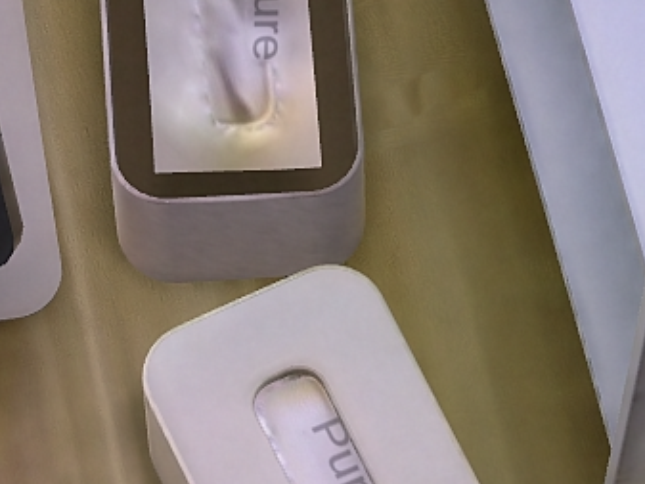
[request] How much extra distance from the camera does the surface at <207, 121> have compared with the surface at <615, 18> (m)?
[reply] 0.27 metres
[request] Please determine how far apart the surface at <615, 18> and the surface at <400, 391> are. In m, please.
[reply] 0.27 metres
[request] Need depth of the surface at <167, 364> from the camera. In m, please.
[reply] 1.99 metres
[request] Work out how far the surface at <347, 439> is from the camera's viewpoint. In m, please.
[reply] 1.98 metres
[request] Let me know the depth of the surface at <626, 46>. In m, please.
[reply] 1.76 metres
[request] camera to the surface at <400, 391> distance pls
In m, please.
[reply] 1.98 metres
